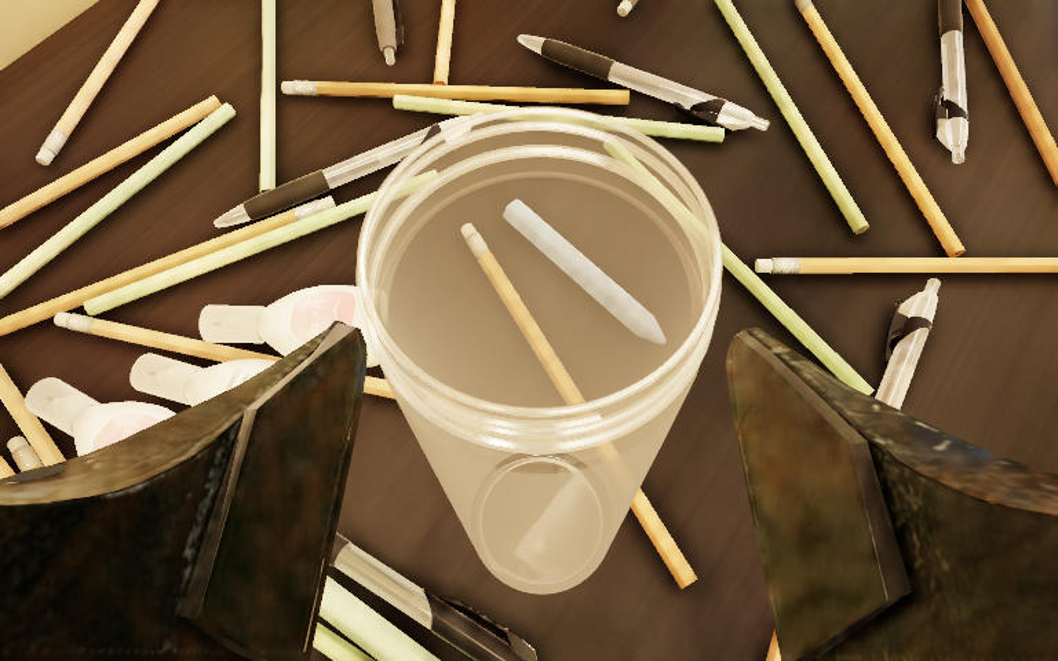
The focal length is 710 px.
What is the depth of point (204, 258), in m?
0.331
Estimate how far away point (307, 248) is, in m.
0.341
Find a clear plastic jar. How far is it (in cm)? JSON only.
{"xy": [572, 309], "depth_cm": 17.7}
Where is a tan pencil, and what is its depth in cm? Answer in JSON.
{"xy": [609, 99], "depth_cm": 37.3}
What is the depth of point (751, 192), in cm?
35.1
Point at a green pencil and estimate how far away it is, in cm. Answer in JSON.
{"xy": [160, 163], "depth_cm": 35.8}
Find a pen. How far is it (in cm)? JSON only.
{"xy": [405, 594], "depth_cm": 26.0}
